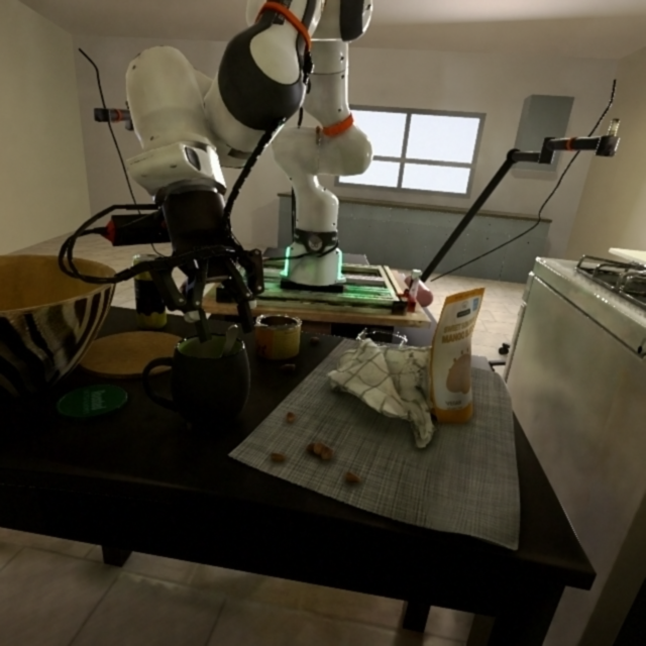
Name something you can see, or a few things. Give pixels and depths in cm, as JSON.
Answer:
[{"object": "cup", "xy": [220, 402], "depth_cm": 53.0}, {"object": "orange food pouch", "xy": [457, 357], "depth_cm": 61.0}, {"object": "checked white cloth", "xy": [392, 391], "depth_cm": 61.6}, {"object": "food tub", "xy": [285, 340], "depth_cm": 76.6}, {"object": "green lid", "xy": [76, 400], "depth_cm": 59.3}, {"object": "grate", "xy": [641, 268], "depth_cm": 86.1}]

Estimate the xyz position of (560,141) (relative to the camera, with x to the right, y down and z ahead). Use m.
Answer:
(0.559, -0.426, 0.992)

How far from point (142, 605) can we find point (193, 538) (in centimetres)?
80.9

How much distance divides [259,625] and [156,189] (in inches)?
42.22

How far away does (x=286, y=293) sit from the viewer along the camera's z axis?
1.109 m

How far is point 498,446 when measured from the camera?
57.5 cm

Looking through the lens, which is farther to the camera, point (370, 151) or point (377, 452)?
point (370, 151)

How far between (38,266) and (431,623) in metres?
1.223

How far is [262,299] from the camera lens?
44.31 inches

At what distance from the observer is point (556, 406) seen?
794 millimetres

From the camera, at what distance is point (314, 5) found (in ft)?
1.835

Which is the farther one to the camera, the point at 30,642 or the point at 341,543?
the point at 30,642

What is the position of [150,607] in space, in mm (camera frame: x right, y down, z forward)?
(-438, 723, 1073)

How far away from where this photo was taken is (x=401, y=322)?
3.624 ft

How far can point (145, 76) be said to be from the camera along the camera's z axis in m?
0.483

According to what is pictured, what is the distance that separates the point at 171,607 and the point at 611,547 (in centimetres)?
102.1

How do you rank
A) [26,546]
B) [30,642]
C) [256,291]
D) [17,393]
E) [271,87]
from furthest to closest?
1. [26,546]
2. [30,642]
3. [17,393]
4. [256,291]
5. [271,87]

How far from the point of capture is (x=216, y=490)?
461 mm
